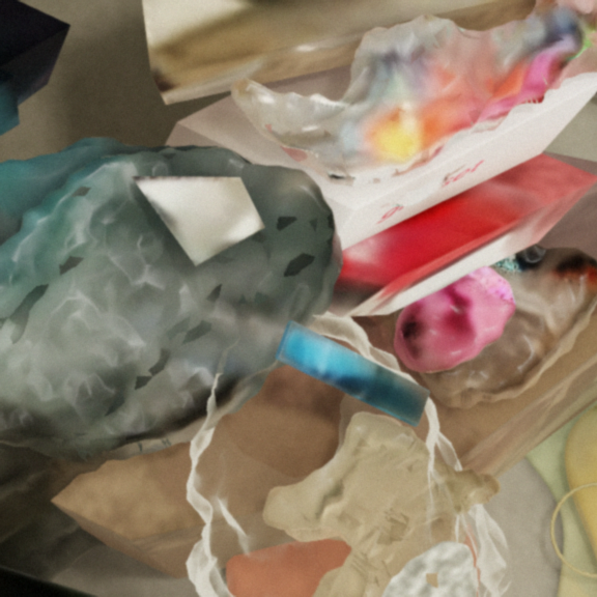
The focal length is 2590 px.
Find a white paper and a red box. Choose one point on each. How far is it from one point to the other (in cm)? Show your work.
White paper: at (182, 206), depth ≈ 130.5 cm
Red box: at (493, 214), depth ≈ 138.3 cm
Offset in the image plane ≈ 16.0 cm
Depth offset = 138.3 - 130.5 = 7.8 cm
Straight-line distance = √(offset in the image plane² + depth offset²) = √(16.0² + 7.8²) = 17.8 cm
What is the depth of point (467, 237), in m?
1.371
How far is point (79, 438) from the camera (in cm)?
135.0
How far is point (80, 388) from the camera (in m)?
1.342
